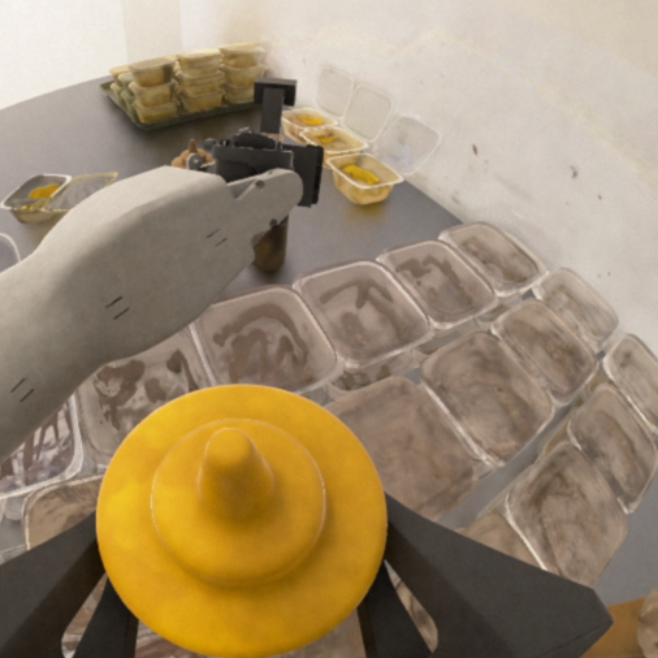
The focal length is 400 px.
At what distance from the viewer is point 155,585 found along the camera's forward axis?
0.175 feet

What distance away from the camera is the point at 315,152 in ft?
1.29

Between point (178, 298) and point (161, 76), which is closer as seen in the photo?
point (178, 298)

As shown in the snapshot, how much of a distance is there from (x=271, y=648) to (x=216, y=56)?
3.772 feet

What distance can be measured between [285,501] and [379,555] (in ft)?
0.08

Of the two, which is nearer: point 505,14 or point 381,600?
point 381,600

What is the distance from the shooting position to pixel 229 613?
0.05 metres

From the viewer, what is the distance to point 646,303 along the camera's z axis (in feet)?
1.68

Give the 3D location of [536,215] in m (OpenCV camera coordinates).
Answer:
(0.369, -0.196, 0.632)

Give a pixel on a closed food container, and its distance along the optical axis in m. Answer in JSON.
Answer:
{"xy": [445, 291], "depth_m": 0.440}

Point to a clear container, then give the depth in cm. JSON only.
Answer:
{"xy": [410, 146], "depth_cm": 74.8}

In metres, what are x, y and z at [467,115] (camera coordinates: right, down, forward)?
(0.268, -0.389, 0.650)

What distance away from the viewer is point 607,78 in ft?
1.36

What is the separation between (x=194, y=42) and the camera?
4.352 feet

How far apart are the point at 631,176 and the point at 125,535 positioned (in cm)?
68.6

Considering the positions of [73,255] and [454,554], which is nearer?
[454,554]

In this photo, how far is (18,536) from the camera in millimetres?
291

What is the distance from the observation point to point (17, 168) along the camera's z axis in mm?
738

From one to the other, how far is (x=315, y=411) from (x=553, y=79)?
67.9 centimetres
